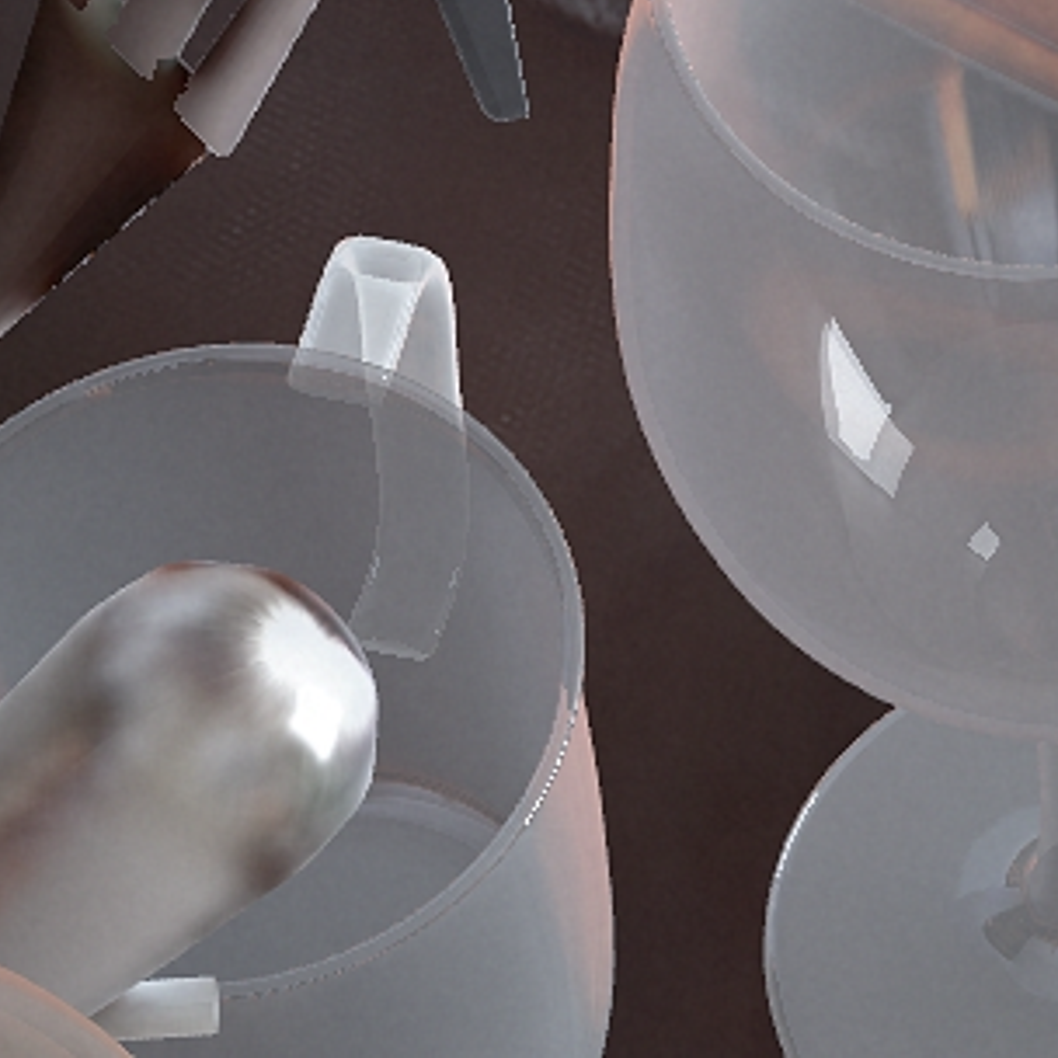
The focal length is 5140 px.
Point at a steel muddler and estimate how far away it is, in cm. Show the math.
Position in the image: (33, 864)
Edges: (22, 678), (250, 906)
Span in pixels = sqrt((250 - 22)**2 + (906 - 678)**2) = 322 px
Physical span ~ 2.4 cm
Distance from the camera = focal length * physical span / span in pixels = 5140 * 2.4 / 322 = 38.3 cm
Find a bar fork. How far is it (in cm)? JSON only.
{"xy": [120, 130], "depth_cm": 36.1}
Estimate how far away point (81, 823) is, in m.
0.38
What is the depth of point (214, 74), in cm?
35.5
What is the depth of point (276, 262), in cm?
62.4
